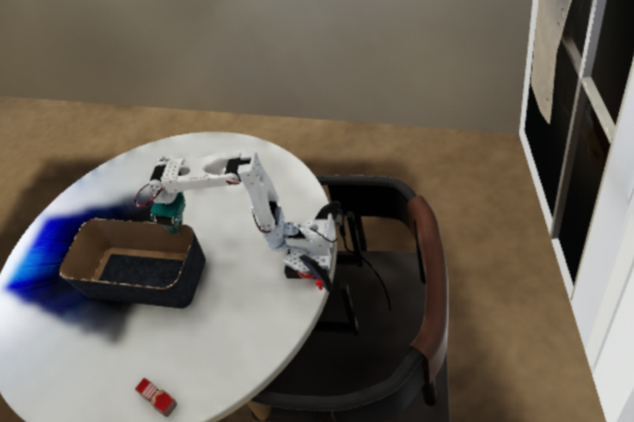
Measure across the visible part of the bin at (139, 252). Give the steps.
Physical span ≈ 26.7 cm
Opposite edges: (66, 253), (203, 269)
Span in the image = √((203 − 66)² + (269 − 253)²) = 138 px
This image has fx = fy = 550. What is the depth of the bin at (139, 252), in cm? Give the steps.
Depth = focal length × physical span / span in the image = 550 × 26.7 / 138 = 106.4 cm
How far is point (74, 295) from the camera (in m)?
1.097
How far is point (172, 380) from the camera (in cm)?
92.0
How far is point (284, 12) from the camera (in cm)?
210.0
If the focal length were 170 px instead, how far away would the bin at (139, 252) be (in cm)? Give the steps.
Depth = focal length × physical span / span in the image = 170 × 26.7 / 138 = 32.9 cm
